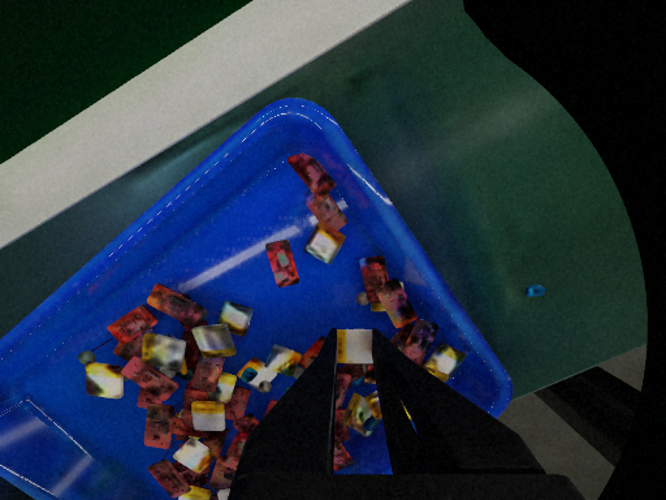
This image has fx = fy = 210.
**Question:** Estimate the camera's range to the white yellow rounded rectangle at column 194, row 460.
1: 15.0 centimeters 2: 24.5 centimeters
**Answer:** 1

**Question:** depth of the surface at column 415, row 20
1: 17.7 centimeters 2: 12.4 centimeters
**Answer:** 2

**Question:** Not the pixel distance, the real one: how far is the white yellow rounded rectangle at column 194, row 460 from the surface at column 579, row 188?
1: 65.7 centimeters 2: 33.0 centimeters
**Answer:** 2

**Question:** depth of the surface at column 557, row 324
1: 16.7 centimeters 2: 31.8 centimeters 3: 60.4 centimeters
**Answer:** 1

**Question:** Report the depth value at the surface at column 441, row 85.
1: 6.6 centimeters 2: 13.1 centimeters
**Answer:** 2

**Question:** How far away does the surface at column 579, row 188 sit from the point where this was shot?
1: 14.5 centimeters 2: 25.8 centimeters 3: 8.2 centimeters 4: 45.9 centimeters
**Answer:** 1

**Question:** Please compute the straight-line distance between the surface at column 415, row 20 and the surface at column 394, row 186.
1: 27.5 centimeters 2: 13.5 centimeters 3: 9.4 centimeters 4: 19.2 centimeters
**Answer:** 3

**Question:** Looking at this photo, what's the depth of the surface at column 559, row 162?
1: 14.2 centimeters 2: 6.8 centimeters 3: 60.8 centimeters 4: 29.4 centimeters
**Answer:** 1

